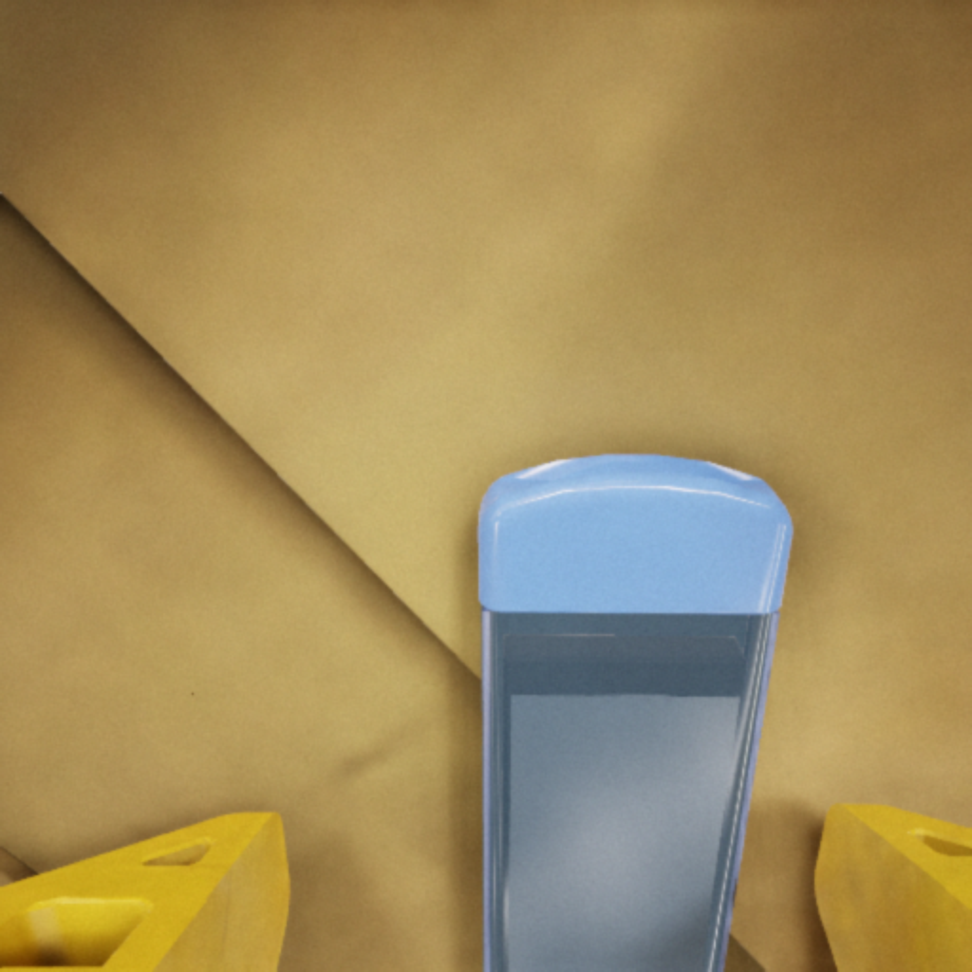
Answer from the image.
(1) Compute the x-y correction (tool frame, no approach) needed to point the gripper at the surface at column 881, row 523.
Solution: Move 3.4 centimetres to the right and 3.8 centimetres up.
(2) Compute the x-y correction (tool frame, no approach) needed to point the gripper at the surface at column 175, row 331.
Solution: Move 3.9 centimetres to the left and 5.8 centimetres up.
(3) Compute the x-y correction (tool frame, no approach) needed to point the gripper at the surface at column 2, row 498.
Solution: Move 6.3 centimetres to the left and 3.9 centimetres up.
(4) What is the forward (approach-axis) distance from the jaw tips to the surface at column 2, row 498?
Solution: Something like 1.4 centimetres.
